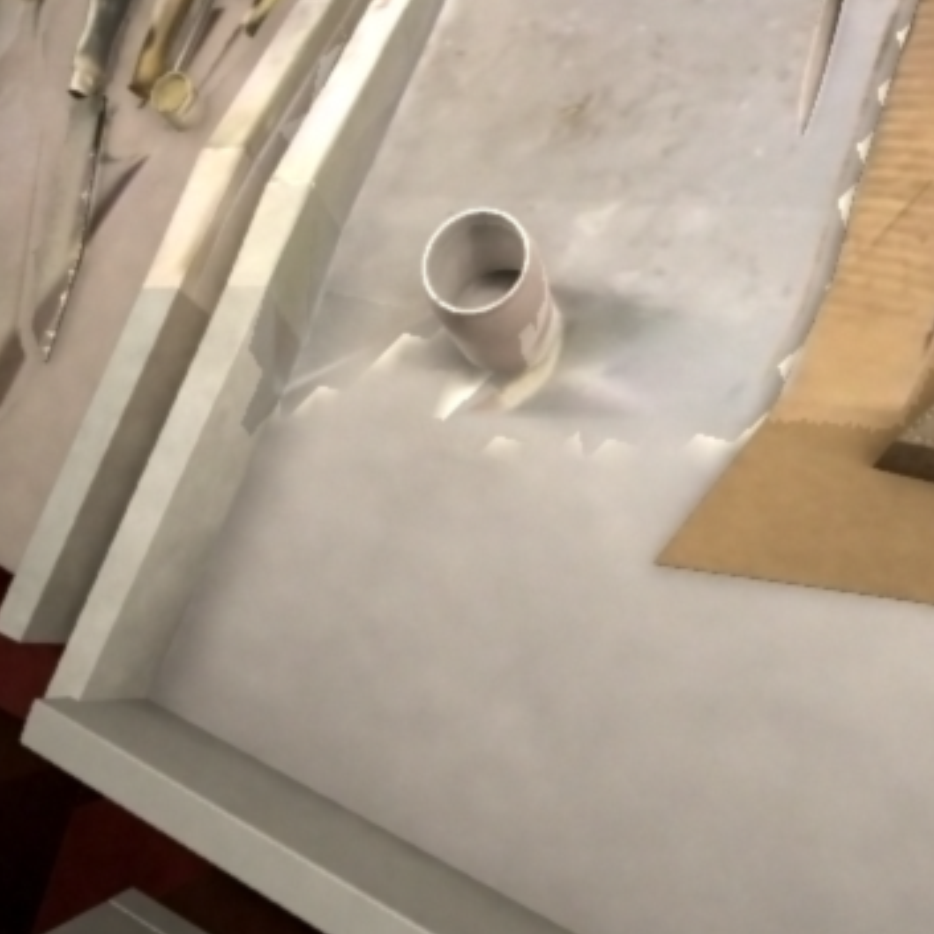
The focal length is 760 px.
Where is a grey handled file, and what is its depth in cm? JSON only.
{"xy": [85, 146], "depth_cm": 52.8}
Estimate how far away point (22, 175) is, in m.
0.558
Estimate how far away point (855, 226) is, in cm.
35.8
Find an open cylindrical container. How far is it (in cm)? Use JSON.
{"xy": [490, 268], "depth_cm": 40.3}
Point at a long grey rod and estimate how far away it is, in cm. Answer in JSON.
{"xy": [818, 43], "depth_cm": 37.7}
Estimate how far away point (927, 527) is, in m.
0.340
